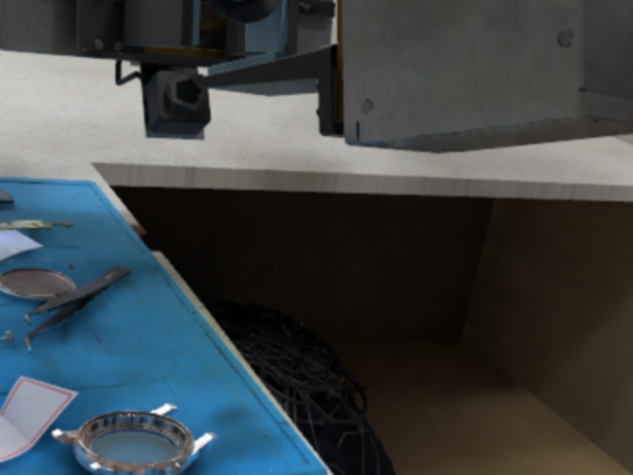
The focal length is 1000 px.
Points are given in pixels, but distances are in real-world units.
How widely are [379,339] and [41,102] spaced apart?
29.58 inches

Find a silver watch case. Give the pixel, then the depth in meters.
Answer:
[138, 461], 0.381 meters

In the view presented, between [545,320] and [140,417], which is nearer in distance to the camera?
[140,417]

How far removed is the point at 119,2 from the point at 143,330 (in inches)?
6.29

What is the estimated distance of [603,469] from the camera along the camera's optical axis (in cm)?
125.9

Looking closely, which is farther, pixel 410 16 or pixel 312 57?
pixel 312 57

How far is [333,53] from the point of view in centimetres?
30.2

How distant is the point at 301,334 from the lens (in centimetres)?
120.2

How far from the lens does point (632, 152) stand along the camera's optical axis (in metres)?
1.240

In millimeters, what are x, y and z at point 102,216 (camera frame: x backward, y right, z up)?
(-650, -135, 13)

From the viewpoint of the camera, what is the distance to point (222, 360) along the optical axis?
1.585ft

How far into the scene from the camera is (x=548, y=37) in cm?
23.8

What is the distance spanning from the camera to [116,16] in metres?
0.433

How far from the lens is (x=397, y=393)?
1.371 meters

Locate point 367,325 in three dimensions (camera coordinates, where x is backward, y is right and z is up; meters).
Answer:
(-1.510, 0.079, -0.134)

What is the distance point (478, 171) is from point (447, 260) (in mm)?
565

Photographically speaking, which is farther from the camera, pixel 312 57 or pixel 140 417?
pixel 140 417

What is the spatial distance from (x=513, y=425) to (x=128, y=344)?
3.109ft
